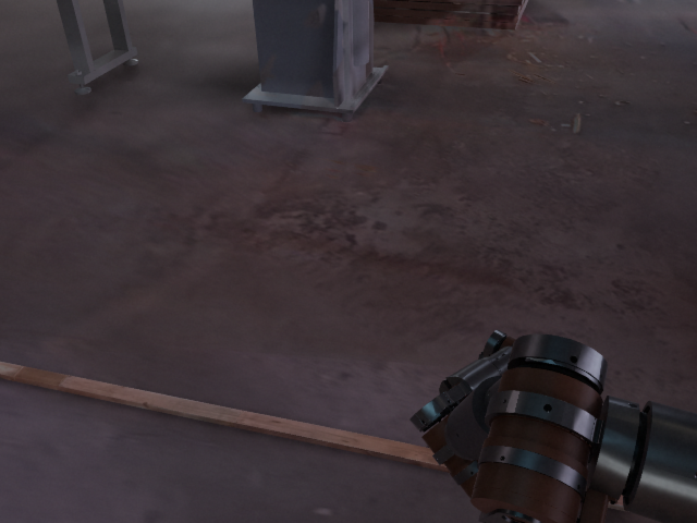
[request] What is the distance between the camera and the long wood strip at x=28, y=373?
a. 166 cm b. 81 cm
[reply] a. 166 cm
[request] What is the distance between the camera and pixel x=220, y=140?
a. 167 cm b. 60 cm c. 278 cm d. 100 cm
[reply] c. 278 cm
[request] What is the distance between the camera and pixel x=632, y=471?
a. 114 cm b. 55 cm
[reply] b. 55 cm
[request] What is the distance between the camera and pixel x=398, y=170?
a. 137 cm b. 252 cm
[reply] b. 252 cm
[request] What is the distance between the camera and pixel x=415, y=116?
a. 149 cm b. 293 cm
[reply] b. 293 cm
[request] What is the distance between the camera and pixel x=99, y=323?
a. 350 cm b. 184 cm c. 97 cm
[reply] b. 184 cm
[request] At what distance from the camera does pixel x=465, y=476 appear?
a. 91 cm b. 64 cm c. 128 cm
[reply] a. 91 cm
